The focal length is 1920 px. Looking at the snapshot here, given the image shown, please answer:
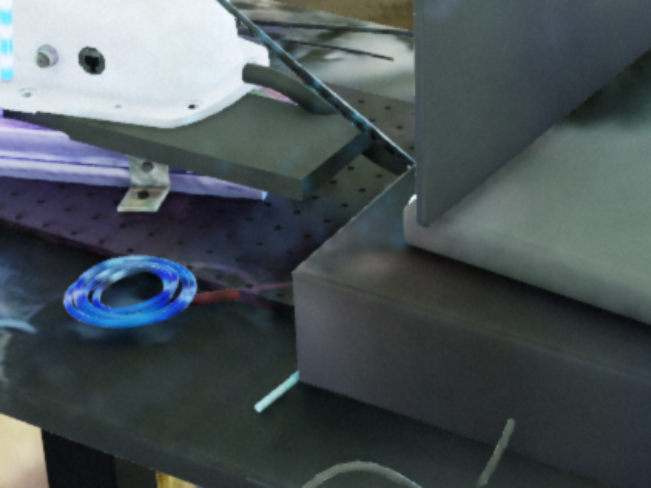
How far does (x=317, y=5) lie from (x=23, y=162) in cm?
87.7

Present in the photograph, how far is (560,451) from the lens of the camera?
3.717ft

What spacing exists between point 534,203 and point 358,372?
15.2 centimetres

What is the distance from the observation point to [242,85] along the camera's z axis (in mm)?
1444

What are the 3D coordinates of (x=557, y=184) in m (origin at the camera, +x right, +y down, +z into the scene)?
(0.146, -0.037, 1.203)

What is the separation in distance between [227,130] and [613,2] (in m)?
0.295

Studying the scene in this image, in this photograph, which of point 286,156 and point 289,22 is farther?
point 289,22

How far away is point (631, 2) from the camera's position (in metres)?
1.322

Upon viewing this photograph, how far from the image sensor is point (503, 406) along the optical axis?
114.1cm

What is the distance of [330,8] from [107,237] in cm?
96.9

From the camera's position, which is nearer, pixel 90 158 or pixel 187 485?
pixel 90 158

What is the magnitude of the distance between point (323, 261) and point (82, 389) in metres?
0.182

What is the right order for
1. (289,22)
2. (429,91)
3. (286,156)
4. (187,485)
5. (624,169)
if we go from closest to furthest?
(429,91) → (624,169) → (286,156) → (289,22) → (187,485)

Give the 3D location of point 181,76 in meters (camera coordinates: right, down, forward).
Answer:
(-0.106, -0.123, 1.418)

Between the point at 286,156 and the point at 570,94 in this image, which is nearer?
the point at 570,94

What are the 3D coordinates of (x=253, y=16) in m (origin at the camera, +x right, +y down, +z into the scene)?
(-0.065, -0.205, 1.734)

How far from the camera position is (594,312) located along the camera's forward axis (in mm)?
1133

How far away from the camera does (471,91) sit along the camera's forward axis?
3.850 ft

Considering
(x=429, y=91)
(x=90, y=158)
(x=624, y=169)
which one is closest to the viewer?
(x=429, y=91)

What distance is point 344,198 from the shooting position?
1.419m

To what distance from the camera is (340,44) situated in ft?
5.499

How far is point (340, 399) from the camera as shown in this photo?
3.990 ft

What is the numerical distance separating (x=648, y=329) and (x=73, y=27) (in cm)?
52.5
